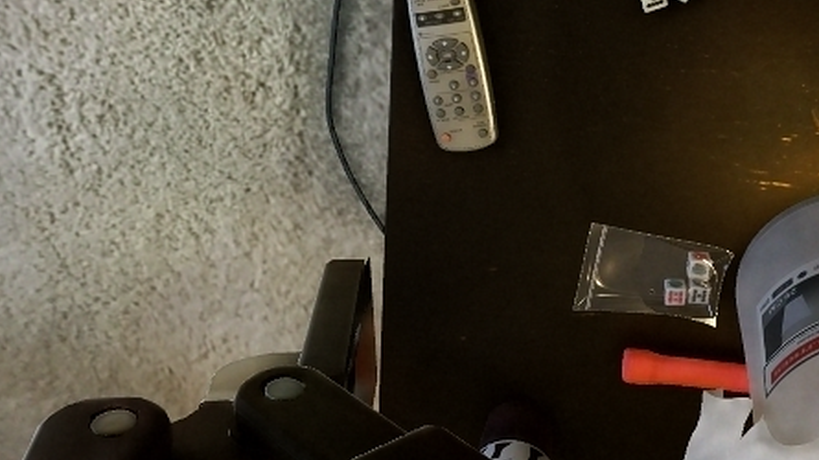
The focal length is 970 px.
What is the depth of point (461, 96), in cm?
70.7
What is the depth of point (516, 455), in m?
0.813
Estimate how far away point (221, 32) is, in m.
1.132
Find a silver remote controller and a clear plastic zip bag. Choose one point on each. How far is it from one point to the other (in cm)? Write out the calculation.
Silver remote controller: at (438, 32), depth: about 67.8 cm
Clear plastic zip bag: at (680, 280), depth: about 77.6 cm
Gap across the image: about 25.4 cm
Depth gap = 77.6 - 67.8 = 9.8 cm
Distance = sqrt(gap across the image^2 + depth gap^2) = sqrt(25.4^2 + 9.8^2) = 27.2 cm
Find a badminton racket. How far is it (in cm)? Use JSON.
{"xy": [680, 368], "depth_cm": 81.1}
